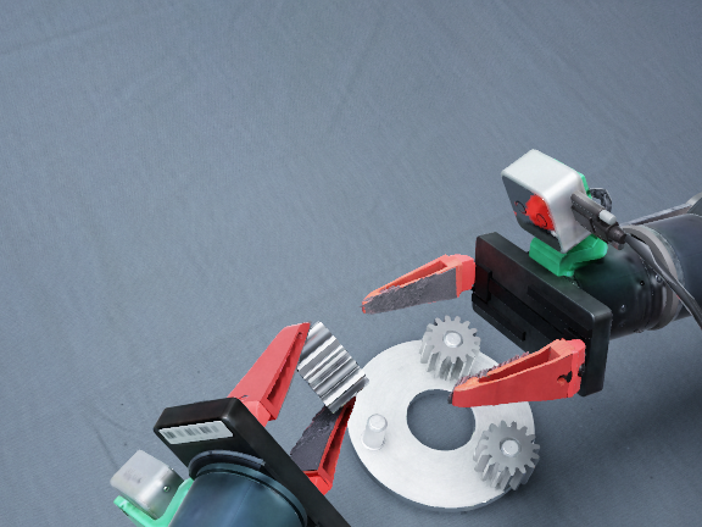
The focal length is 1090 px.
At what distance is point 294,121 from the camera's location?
3.151ft

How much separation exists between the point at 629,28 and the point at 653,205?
0.236 meters

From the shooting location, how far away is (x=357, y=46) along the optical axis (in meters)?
1.030

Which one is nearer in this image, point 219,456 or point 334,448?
point 219,456

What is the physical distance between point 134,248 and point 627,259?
1.346ft

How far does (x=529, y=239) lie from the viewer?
908mm

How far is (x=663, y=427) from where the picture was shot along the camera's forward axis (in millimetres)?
810

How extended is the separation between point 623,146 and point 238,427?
0.614 meters

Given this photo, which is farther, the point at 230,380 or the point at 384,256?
the point at 384,256

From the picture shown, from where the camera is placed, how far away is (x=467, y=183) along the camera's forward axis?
93.9 cm

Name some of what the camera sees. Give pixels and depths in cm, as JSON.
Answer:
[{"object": "silver gear", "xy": [335, 389], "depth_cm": 55.3}]

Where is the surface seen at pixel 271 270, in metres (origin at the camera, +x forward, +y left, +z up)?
(0.857, 0.063, -0.005)

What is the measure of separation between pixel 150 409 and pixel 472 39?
50.2 centimetres

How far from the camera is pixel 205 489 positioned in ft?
1.608

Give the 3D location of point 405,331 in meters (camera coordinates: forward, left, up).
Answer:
(0.836, -0.042, -0.052)

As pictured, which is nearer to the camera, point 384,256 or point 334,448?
point 334,448

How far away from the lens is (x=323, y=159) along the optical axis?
3.073ft

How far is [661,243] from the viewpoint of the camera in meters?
0.613
